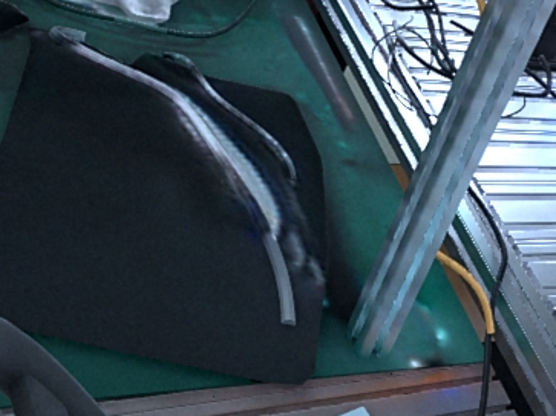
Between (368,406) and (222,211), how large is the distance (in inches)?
8.40

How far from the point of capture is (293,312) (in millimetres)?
806

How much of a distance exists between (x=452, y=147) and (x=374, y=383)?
22.3 cm

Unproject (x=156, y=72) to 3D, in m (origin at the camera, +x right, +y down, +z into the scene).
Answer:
(-0.118, -0.133, 0.990)

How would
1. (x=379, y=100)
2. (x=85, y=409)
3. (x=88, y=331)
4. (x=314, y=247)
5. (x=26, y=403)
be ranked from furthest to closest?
1. (x=379, y=100)
2. (x=314, y=247)
3. (x=88, y=331)
4. (x=85, y=409)
5. (x=26, y=403)

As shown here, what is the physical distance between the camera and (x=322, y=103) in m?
1.05

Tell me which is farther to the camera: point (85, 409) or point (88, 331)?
point (88, 331)

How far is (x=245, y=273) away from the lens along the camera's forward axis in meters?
0.83

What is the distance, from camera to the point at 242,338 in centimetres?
77.9

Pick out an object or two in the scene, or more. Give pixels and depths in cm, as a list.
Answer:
- tissue (141,0): 106.8 cm

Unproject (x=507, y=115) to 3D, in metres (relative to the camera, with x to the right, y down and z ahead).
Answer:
(0.248, -0.100, 1.063)

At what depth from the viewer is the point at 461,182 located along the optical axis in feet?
2.31

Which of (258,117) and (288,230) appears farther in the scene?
(258,117)

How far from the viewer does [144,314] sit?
769 mm

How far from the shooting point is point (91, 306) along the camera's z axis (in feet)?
2.50

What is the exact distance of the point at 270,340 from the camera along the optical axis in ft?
2.58

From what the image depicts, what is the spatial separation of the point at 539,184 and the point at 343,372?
1.091 ft

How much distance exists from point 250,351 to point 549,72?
0.49 m
